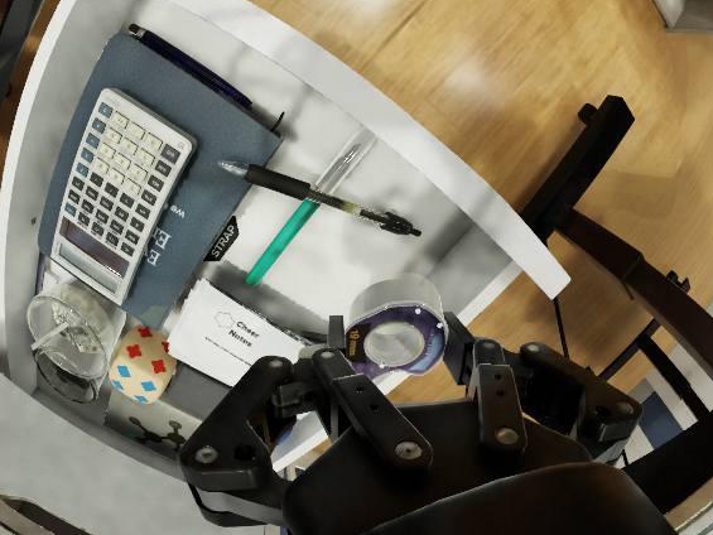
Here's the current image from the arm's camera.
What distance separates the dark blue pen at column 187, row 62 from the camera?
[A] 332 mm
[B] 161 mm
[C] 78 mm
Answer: [B]
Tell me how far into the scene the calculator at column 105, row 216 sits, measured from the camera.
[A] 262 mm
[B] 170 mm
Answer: [B]
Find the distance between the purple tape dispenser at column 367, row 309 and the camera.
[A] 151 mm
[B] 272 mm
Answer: [A]
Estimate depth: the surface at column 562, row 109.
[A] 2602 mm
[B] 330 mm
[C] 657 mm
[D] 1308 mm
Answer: [C]
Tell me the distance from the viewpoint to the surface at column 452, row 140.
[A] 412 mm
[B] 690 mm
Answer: [B]
